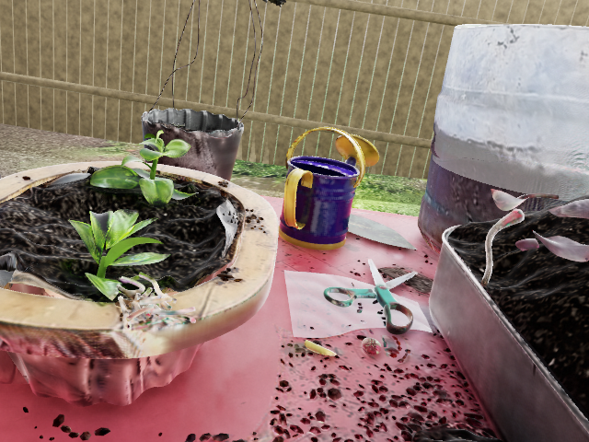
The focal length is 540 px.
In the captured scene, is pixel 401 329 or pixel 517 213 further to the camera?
pixel 401 329

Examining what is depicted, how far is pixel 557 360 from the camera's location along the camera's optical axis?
0.330 m

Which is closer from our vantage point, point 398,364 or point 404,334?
point 398,364

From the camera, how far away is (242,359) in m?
0.429

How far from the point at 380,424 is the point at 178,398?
14.2cm

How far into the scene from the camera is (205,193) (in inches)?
19.35

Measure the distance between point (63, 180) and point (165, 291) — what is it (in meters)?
0.223

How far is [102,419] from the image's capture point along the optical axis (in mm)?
346

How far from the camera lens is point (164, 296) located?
292 mm

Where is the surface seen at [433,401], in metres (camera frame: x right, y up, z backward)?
(0.106, -0.137, -0.417)

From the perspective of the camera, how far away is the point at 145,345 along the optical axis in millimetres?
280

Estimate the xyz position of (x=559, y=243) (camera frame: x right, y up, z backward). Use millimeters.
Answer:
(177, -15, -368)

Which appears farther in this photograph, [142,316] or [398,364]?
[398,364]

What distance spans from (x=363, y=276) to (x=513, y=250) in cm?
18.1

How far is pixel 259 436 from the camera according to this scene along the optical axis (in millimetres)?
353

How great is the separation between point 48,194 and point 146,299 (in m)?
0.207

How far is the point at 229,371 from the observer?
0.412 m
